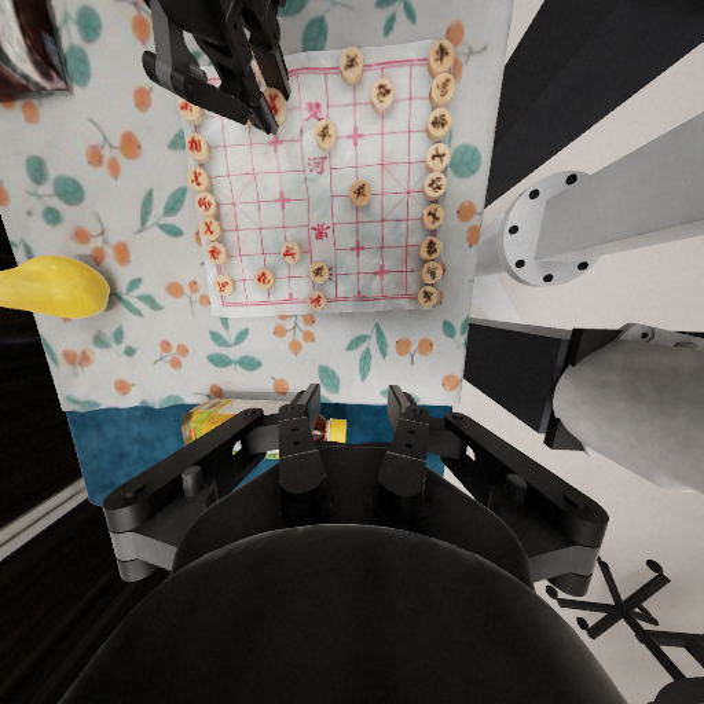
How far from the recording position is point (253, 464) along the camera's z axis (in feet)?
0.331

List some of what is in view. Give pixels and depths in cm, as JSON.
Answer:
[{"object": "black general chess disc", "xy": [436, 186], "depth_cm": 23.2}, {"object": "yellow pear", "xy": [46, 279], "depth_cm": 22.5}, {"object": "wooden chess disc", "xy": [444, 94], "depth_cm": 21.5}, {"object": "red elephant chess disc", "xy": [200, 146], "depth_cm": 23.4}, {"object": "white chess board sheet", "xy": [271, 169], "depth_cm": 24.4}]

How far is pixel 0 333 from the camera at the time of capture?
318 millimetres

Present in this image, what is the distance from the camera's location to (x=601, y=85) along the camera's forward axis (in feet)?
1.021

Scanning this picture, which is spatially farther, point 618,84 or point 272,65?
point 618,84

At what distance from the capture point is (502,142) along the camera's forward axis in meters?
0.422

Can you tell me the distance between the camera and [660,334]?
255mm

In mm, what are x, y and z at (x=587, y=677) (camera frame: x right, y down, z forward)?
(22, 30, 20)

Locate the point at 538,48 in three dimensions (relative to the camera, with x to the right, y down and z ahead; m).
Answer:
(0.294, -0.478, 0.334)

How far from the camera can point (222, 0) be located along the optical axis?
11.0 centimetres

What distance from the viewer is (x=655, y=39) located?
25.6 cm

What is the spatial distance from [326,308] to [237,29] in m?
0.206

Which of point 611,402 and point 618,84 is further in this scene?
point 618,84

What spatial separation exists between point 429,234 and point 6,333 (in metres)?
0.635

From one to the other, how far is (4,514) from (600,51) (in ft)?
3.603

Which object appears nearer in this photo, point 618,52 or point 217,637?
point 217,637

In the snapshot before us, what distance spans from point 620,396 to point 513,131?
491 millimetres

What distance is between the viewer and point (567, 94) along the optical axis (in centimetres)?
32.5
